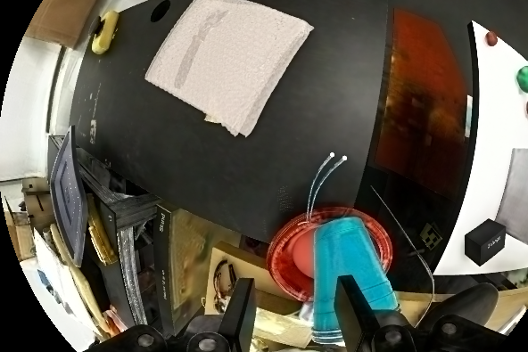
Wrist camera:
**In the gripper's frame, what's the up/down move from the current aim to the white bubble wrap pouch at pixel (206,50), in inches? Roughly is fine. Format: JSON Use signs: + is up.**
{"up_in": 10}

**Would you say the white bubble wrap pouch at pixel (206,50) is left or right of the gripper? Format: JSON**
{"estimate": "left"}

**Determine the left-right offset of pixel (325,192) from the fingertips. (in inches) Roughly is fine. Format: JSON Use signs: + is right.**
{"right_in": 2}

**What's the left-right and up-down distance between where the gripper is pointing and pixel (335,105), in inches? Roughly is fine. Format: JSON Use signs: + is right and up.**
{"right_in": 3, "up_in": 6}

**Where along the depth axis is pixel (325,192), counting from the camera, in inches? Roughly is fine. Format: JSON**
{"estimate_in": 11}

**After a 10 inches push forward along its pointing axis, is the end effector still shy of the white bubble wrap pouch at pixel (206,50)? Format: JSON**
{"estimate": false}

